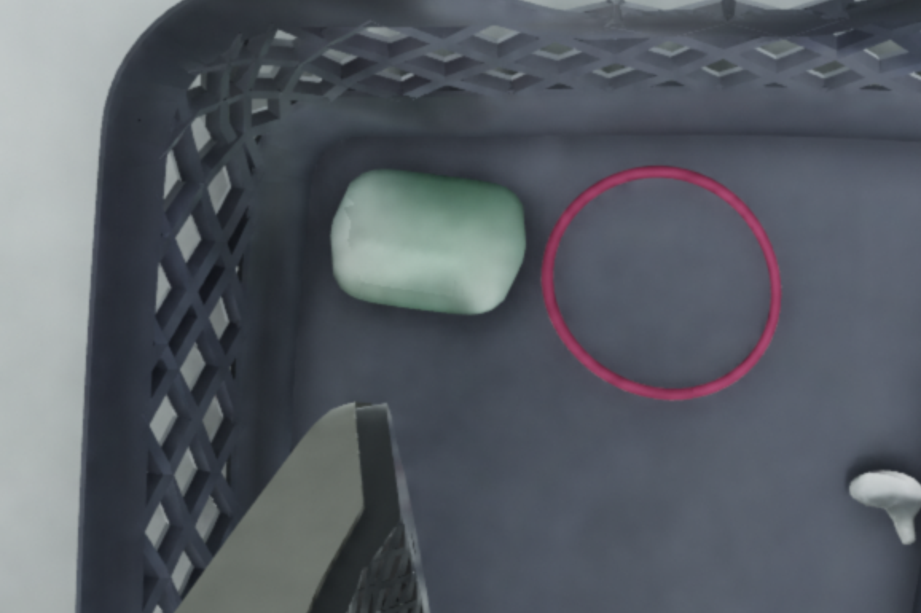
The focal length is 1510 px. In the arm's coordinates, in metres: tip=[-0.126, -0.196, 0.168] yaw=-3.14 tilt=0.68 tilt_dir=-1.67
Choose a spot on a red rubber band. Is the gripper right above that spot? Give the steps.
Red rubber band: pixel (673, 392)
Where the gripper would land: (656, 343)
Gap right in the picture ≈ 0.002 m
Gap up in the picture ≈ -0.008 m
Picture right, in the arm's axes = (cos(yaw), sin(yaw)) = (cos(-3.14), sin(-3.14)) = (-1.000, -0.002)
Picture up, in the arm's axes = (-sin(yaw), cos(yaw)) = (0.002, -1.000)
Move = gap right · picture right + gap up · picture up = 0.002 · (-1.000, -0.002) + (-0.008) · (0.002, -1.000) = (-0.002, 0.008) m
Target = tip + move = (-0.126, -0.196) + (-0.002, 0.008) = (-0.128, -0.188) m
Length of the move = √((-0.002)² + 0.008²) = 0.008 m
Lined up (within 0.02 m)? 0.008 < 0.02, so yes
